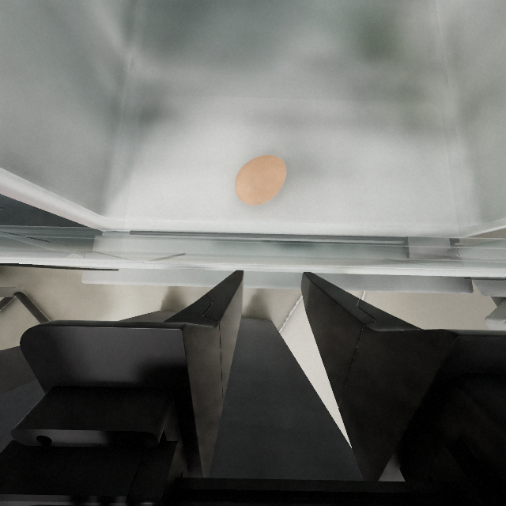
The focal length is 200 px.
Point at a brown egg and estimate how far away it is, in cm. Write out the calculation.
Location: (256, 183)
Opposite edges: (240, 199), (280, 159)
Size in pixels = √((280 − 240)² + (199 − 159)²) = 57 px
Real size ≈ 5.5 cm
Depth = focal length × real size / size in pixels = 200 × 5.5 / 57 = 19.3 cm
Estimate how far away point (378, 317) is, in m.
0.062
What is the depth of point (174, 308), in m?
0.892
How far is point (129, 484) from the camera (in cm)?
3.1
